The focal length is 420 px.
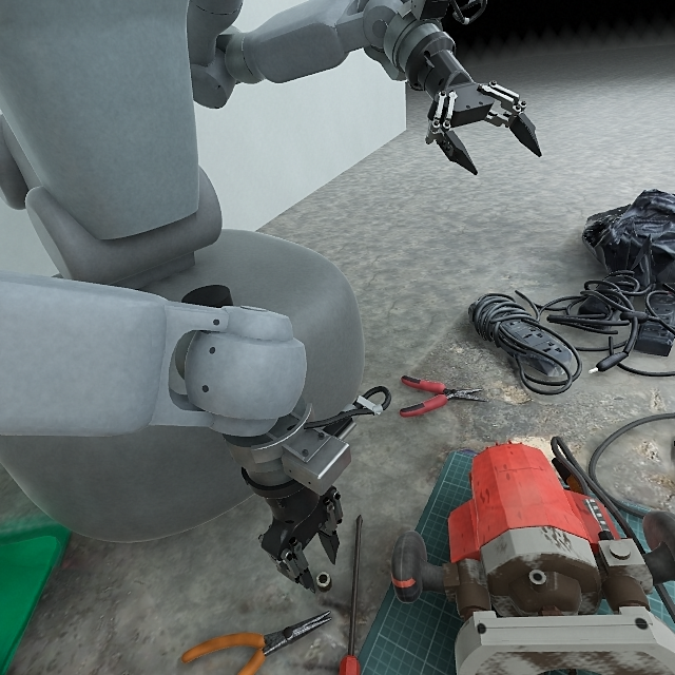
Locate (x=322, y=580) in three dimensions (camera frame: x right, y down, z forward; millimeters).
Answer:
(-19, 294, 514)

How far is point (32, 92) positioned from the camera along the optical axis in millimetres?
386

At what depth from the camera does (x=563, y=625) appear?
12.46 inches

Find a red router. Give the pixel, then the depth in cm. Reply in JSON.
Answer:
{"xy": [550, 569], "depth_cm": 38.5}

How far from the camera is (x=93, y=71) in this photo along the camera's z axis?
38.7 centimetres

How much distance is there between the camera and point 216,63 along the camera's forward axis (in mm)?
737

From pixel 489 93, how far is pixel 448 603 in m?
0.603

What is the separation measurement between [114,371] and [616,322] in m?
0.827

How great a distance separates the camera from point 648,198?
933 mm

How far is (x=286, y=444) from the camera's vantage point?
13.17 inches

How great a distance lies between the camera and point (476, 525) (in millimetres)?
462

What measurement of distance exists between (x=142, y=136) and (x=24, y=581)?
0.577 metres

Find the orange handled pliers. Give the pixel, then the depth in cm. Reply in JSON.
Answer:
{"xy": [253, 664], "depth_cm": 44.3}

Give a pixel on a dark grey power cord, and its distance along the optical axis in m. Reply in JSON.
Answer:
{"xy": [573, 468], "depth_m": 0.499}

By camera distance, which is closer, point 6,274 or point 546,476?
point 6,274

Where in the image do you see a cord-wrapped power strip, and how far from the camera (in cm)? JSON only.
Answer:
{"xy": [556, 359], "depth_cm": 71.1}

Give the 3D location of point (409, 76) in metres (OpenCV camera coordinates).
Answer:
(0.095, -0.342, 0.557)

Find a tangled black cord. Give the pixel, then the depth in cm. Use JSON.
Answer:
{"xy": [606, 293], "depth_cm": 85.2}

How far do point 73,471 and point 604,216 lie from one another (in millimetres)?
1385

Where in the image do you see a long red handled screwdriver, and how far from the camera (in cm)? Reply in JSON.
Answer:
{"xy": [347, 663], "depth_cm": 42.3}

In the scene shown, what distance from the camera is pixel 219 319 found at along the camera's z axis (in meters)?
0.307

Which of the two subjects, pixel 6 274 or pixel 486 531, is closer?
pixel 6 274
